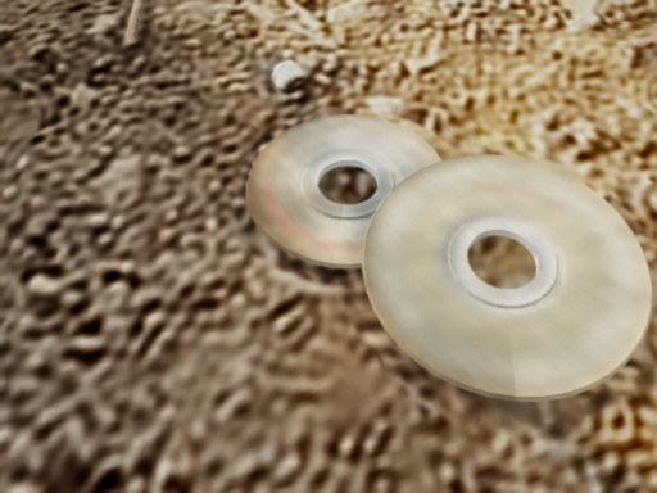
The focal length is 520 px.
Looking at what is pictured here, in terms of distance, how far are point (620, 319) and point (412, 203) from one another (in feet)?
0.171

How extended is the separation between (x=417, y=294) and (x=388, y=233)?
0.058 feet

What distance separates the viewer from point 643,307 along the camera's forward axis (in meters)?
0.112

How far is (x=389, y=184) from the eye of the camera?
0.456ft

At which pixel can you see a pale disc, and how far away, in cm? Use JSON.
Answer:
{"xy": [565, 321], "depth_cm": 11.1}

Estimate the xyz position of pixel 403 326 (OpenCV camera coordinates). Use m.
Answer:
(0.016, 0.017, 0.112)

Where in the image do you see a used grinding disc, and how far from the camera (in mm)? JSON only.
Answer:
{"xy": [321, 227], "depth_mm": 132}

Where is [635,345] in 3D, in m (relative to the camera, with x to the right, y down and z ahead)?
(0.063, 0.020, 0.107)

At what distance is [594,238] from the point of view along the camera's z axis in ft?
0.400

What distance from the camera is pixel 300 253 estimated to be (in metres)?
0.127

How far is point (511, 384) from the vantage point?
0.104m

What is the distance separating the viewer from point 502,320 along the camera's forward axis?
11.3 cm

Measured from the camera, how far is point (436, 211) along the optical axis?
5.05 inches

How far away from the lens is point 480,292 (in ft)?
0.379

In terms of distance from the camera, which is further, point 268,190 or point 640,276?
point 268,190

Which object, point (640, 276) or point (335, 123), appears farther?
point (335, 123)

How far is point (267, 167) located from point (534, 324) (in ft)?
0.255
